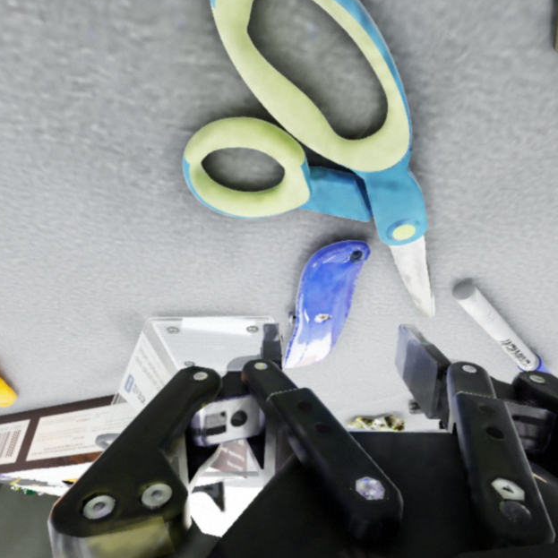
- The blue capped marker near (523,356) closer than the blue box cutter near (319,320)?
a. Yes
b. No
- b
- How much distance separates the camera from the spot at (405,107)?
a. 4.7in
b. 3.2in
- a
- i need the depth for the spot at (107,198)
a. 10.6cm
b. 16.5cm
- b
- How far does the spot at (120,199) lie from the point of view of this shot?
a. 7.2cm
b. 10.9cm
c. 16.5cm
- c
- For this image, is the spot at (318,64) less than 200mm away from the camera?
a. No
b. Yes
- b
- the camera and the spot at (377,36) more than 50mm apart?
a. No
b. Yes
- b
